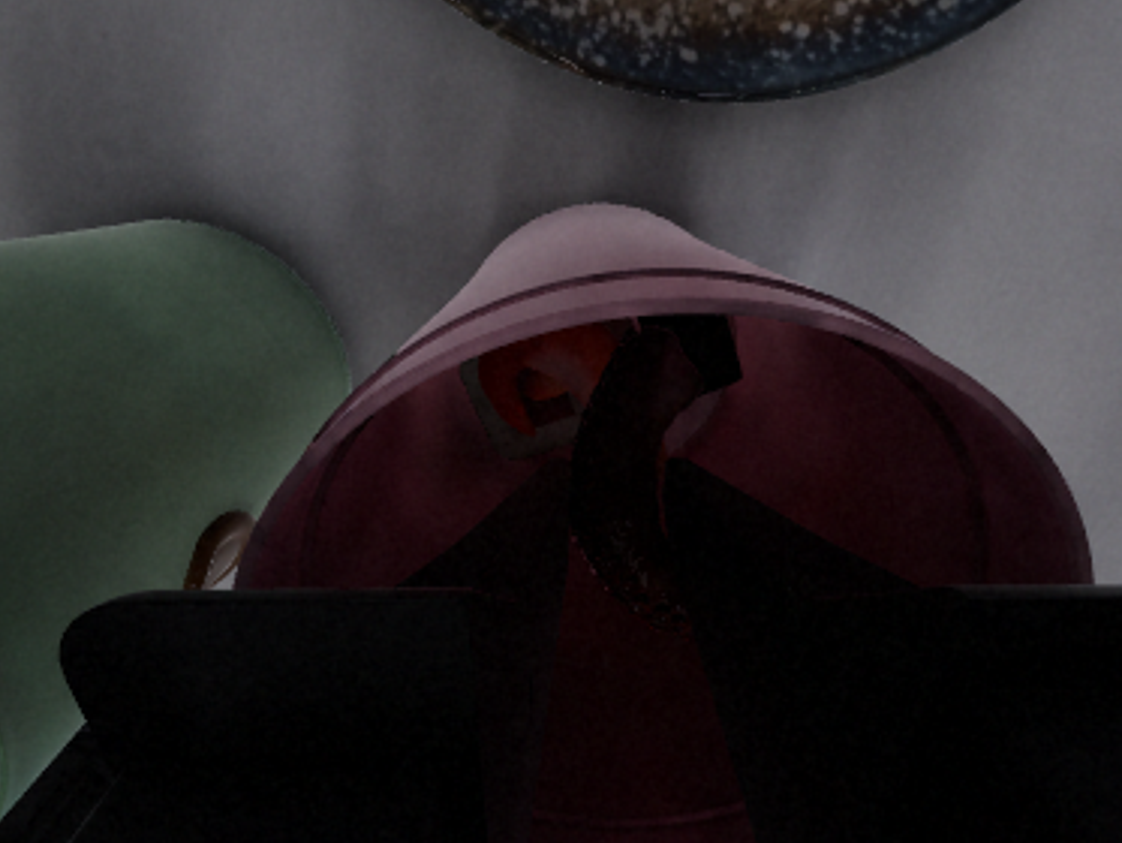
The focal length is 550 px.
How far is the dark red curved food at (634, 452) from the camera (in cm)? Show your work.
Physical size ≈ 5.5 cm
Edge pixels: (626, 608), (641, 328)
Size in the image = sqrt((641 - 626)^2 + (608 - 328)^2) = 280 px
Distance from the camera = focal length * physical size / size in the image = 550 * 5.5 / 280 = 10.8 cm
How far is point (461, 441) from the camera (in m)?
0.182
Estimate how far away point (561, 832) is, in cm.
10.1
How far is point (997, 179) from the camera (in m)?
0.190
